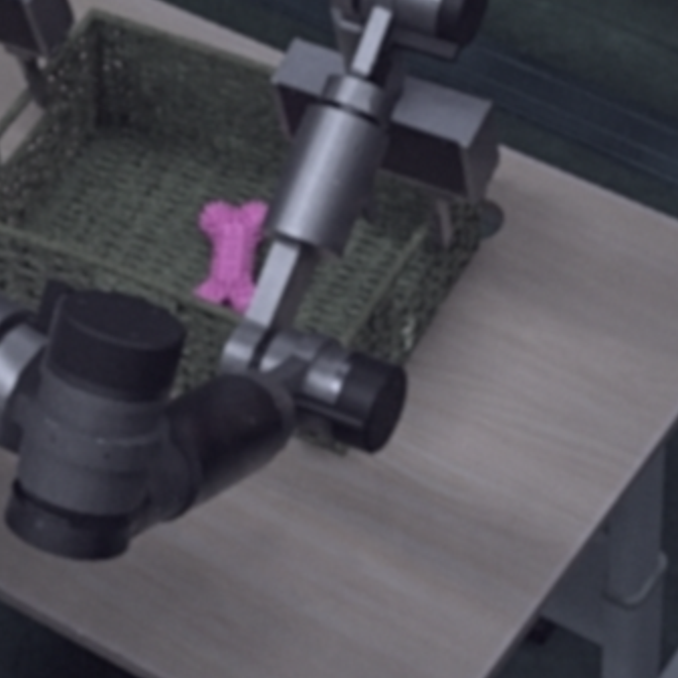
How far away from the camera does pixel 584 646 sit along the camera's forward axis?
2.85 meters

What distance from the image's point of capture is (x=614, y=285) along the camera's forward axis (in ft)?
7.67

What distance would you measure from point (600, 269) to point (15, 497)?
0.89m

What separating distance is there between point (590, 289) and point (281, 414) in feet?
2.04

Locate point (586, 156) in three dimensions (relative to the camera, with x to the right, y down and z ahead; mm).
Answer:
(286, -212, 3289)

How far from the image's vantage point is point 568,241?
2.37 meters

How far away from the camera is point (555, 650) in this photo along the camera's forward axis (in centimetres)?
285.2

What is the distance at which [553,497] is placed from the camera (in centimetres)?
220.3

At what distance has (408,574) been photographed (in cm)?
216.5

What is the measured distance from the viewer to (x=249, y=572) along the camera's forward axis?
7.135 feet

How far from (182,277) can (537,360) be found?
1.012ft

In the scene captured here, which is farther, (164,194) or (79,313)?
(164,194)

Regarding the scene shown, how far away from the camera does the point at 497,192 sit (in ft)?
7.92

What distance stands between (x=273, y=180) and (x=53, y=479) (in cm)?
90.9

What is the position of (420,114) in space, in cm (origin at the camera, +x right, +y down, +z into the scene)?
(5.9, -16.2, 203.5)

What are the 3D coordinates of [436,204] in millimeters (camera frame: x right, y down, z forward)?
(74, -101, 2132)

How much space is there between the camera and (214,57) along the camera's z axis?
2372mm

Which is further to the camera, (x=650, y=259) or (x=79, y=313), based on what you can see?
(x=650, y=259)

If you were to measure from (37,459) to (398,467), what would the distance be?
27.95 inches

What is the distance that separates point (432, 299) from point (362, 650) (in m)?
0.33

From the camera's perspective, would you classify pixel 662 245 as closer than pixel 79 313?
No
